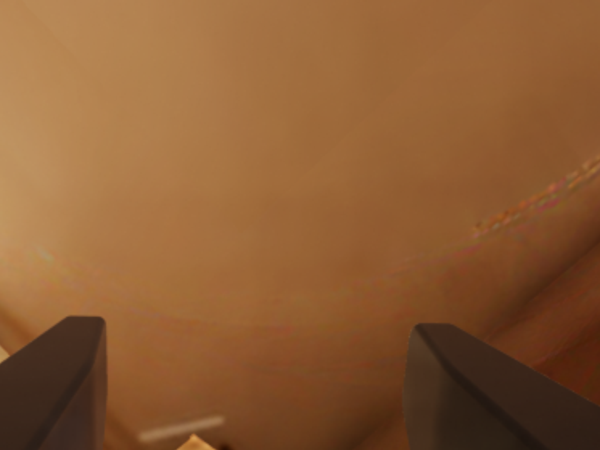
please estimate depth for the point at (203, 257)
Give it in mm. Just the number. 209
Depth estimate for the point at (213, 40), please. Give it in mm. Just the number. 200
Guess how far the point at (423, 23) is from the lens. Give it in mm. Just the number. 202
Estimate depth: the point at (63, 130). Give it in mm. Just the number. 202
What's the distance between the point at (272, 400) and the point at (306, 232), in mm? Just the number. 36
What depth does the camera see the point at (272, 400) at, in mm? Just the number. 216
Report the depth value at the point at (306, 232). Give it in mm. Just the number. 209
